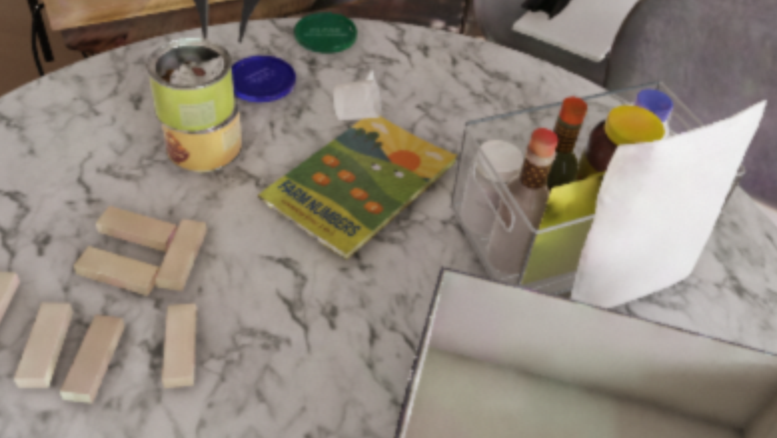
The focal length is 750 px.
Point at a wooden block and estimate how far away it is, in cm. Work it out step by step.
Position in the image: (100, 345)
Endpoints: (74, 401), (113, 316)
Size in pixels = sqrt((113 - 74)^2 + (401 - 316)^2) = 94 px
Real size: about 7.8 cm
Depth = focal length * real size / size in pixels = 750 * 7.8 / 94 = 62.2 cm
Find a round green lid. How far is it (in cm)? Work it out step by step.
Position in the image: (338, 39)
Endpoints: (294, 33), (357, 33)
Size in pixels = 357 - 294 = 63 px
Real size: about 8.7 cm
Depth = focal length * real size / size in pixels = 750 * 8.7 / 63 = 103.6 cm
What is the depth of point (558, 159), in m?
0.740
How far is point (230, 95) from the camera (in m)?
0.806
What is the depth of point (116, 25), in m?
1.127
